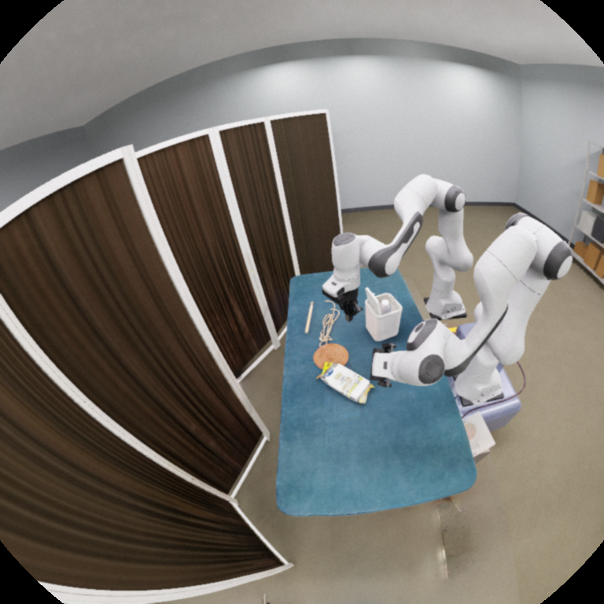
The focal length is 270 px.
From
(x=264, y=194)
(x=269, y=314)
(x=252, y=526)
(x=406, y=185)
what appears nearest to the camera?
(x=406, y=185)

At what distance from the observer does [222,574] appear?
429mm

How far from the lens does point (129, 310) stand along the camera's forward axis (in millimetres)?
662

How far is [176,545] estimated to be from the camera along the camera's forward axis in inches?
15.93

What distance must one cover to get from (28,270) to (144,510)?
2.073 ft

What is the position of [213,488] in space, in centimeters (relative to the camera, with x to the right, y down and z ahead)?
(-45.4, 95.9, 107.5)

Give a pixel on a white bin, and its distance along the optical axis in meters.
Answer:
(390,324), 1.140 meters

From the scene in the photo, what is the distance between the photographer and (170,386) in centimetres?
83.7

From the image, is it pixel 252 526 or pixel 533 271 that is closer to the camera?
pixel 533 271

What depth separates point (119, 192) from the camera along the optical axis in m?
0.559

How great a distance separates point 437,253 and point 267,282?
1.227m

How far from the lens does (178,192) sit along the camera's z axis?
1.169m

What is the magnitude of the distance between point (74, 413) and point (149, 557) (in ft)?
1.258

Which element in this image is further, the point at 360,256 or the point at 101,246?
the point at 360,256

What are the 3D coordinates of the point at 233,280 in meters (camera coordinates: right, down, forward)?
(-0.442, -0.139, 1.661)

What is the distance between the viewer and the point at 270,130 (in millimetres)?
1551

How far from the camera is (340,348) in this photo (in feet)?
3.966

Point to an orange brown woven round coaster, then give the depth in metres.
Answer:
(336, 355), 1.182 metres

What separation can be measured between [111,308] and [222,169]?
1.052 m
